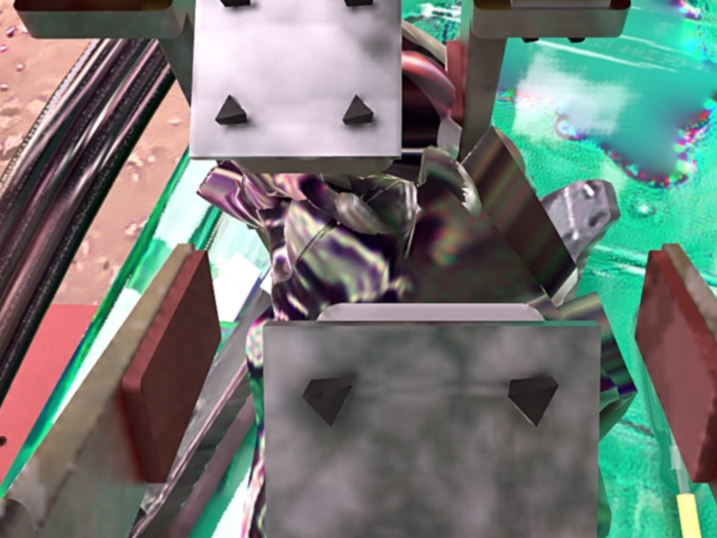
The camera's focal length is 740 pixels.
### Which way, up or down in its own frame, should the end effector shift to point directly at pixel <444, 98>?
up

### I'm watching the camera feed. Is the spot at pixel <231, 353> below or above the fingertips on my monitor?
below

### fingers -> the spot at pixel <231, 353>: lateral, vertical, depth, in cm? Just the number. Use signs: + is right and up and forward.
[-8.8, -12.2, 13.0]

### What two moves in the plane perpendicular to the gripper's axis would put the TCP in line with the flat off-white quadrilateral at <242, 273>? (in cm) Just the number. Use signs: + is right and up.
[-8.8, -10.2]

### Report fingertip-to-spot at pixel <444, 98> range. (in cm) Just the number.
4.2

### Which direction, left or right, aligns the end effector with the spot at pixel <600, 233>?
right

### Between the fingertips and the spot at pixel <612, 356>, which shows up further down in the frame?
the spot at pixel <612, 356>

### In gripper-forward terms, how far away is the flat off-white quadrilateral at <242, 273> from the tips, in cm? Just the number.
16.7

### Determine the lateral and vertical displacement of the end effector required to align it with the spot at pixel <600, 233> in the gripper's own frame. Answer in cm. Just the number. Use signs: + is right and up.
[7.5, -6.7]

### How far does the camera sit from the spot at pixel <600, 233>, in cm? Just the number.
31.8

